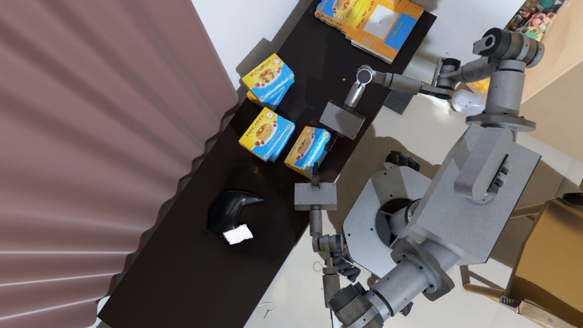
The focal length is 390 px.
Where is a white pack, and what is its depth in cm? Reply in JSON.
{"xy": [239, 234], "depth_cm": 147.3}
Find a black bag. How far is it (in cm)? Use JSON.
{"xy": [225, 203], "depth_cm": 149.1}
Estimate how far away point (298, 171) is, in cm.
149.7
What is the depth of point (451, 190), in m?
0.905
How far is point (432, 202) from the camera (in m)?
0.904
